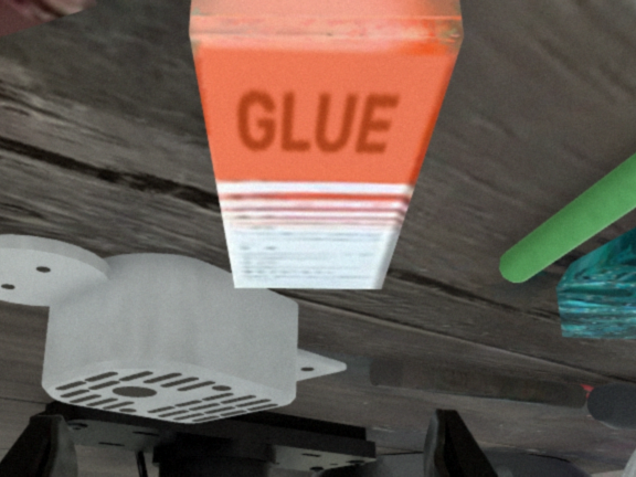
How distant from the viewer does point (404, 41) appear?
10.5 cm

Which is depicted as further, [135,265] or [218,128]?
[135,265]

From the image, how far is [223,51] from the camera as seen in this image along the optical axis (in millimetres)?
105

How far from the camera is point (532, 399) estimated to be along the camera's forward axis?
1.144 feet

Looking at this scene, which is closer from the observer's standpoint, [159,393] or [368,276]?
[368,276]

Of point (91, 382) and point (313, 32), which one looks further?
point (91, 382)

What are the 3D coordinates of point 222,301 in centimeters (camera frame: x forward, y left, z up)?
(22.8, 2.9, -1.9)

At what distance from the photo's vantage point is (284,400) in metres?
0.24

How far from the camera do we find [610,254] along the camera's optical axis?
0.696ft

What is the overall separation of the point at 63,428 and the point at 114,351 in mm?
94

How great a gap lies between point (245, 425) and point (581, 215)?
0.26 m

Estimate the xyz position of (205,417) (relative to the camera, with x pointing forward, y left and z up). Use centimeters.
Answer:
(26.9, 4.0, -6.5)

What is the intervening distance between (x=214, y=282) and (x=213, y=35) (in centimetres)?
13.3

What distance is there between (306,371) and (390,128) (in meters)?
0.18

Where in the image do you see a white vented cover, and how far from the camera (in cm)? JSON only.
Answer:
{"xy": [163, 329], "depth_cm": 21.1}

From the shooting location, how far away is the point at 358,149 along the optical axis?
130mm

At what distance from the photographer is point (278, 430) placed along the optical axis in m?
0.42

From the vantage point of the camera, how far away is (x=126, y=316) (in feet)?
0.70
